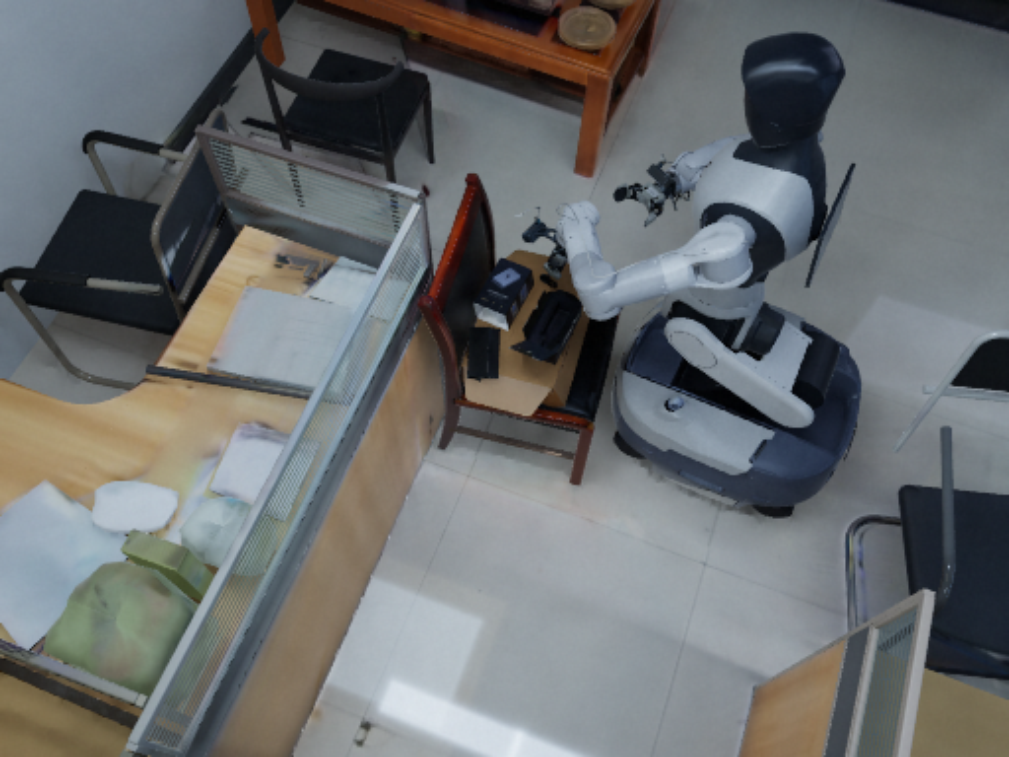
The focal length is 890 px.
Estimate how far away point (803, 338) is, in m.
2.547
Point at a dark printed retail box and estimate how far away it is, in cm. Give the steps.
Position in the image: (499, 300)
Opposite edges: (488, 320), (520, 264)
Apparent size = sqrt((520 - 488)^2 + (320 - 264)^2) = 64 px
Real size ≈ 18.7 cm
Distance from the camera = focal length * real size / apparent size = 890 * 18.7 / 64 = 260.0 cm
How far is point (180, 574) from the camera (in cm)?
173.7
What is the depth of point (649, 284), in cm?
198.7
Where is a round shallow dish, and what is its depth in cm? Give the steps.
Position in the image: (580, 34)
Opposite edges: (558, 27), (616, 27)
Apparent size = 616 - 558 = 58 px
Real size ≈ 20.5 cm
Distance from the camera = focal length * real size / apparent size = 890 * 20.5 / 58 = 314.6 cm
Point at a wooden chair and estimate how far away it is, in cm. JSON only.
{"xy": [466, 241], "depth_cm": 231.8}
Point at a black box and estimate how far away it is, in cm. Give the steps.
Position in the image: (548, 345)
Opposite edges: (530, 315), (569, 337)
Apparent size = sqrt((569 - 530)^2 + (337 - 315)^2) = 45 px
Real size ≈ 12.7 cm
Distance from the camera = focal length * real size / apparent size = 890 * 12.7 / 45 = 251.2 cm
